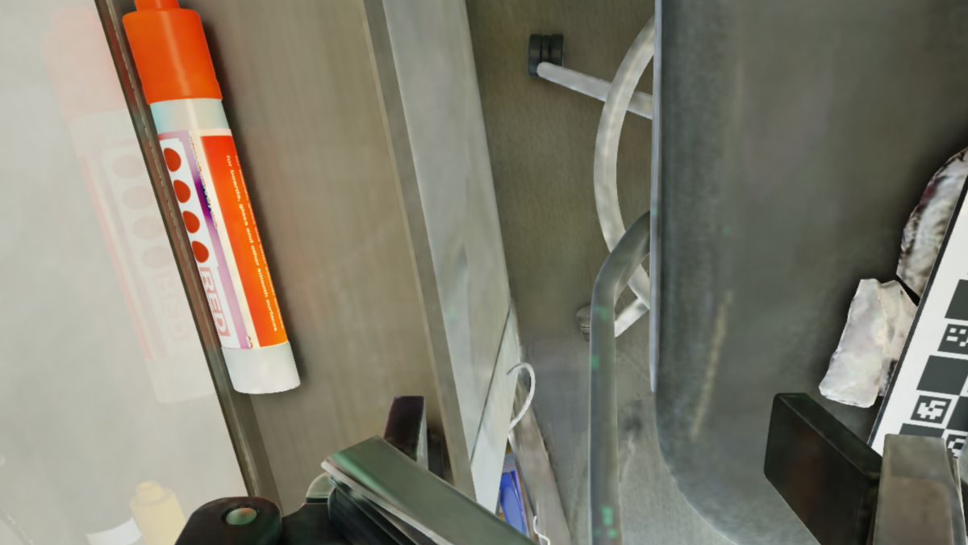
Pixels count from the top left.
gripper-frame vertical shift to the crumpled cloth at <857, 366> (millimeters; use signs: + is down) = 54
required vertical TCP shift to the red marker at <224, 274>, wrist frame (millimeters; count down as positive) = -19
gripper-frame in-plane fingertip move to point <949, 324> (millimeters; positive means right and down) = (199, 29)
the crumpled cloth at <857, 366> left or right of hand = right
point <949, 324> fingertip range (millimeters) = 251
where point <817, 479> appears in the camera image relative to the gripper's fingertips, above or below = below
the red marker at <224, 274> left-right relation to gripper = left
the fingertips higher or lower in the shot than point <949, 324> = lower
